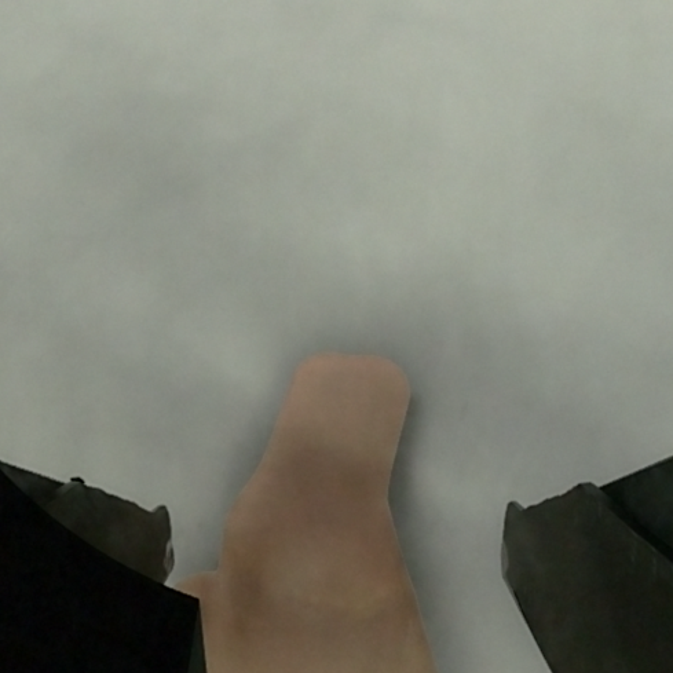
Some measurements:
### Up or down from the gripper's aim in the wrist cam: how far to pixel (545, 669)?
A: 6.6cm down
B: 6.6cm up
A

### how far in front of the tool tip is pixel (545, 669), along the approach
[centimetres]
1.7cm

### is pixel (545, 669) on the gripper's right side
A: No
B: Yes
B

